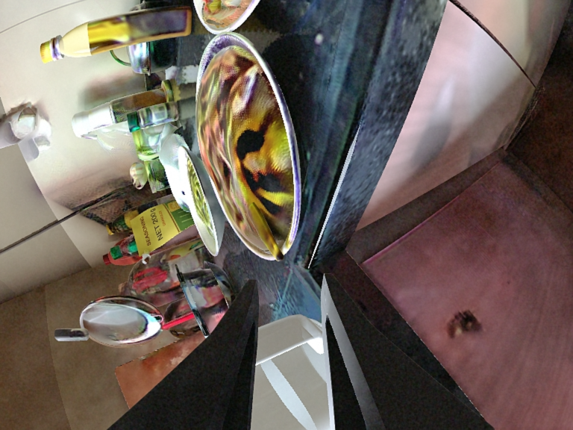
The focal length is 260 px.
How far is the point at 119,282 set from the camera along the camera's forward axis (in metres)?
0.74

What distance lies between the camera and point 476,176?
403mm

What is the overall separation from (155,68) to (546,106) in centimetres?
95.1

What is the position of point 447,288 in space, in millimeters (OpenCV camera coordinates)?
(159, 73, 215)

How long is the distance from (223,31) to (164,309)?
793 mm

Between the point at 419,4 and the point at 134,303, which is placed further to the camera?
the point at 134,303

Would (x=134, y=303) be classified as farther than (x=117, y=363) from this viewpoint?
No

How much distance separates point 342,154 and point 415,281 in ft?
0.52

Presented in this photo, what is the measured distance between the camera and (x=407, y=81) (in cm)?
10.7

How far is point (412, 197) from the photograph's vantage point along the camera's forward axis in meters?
0.27

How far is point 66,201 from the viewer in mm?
546

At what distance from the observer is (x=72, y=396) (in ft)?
1.46

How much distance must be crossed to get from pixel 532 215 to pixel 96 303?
90.4cm

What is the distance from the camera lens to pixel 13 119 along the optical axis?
1.002 feet

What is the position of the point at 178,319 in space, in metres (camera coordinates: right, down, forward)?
(-0.264, 0.255, 0.561)

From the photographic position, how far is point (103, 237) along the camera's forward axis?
70.6cm

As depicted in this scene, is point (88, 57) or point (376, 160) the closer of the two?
point (376, 160)
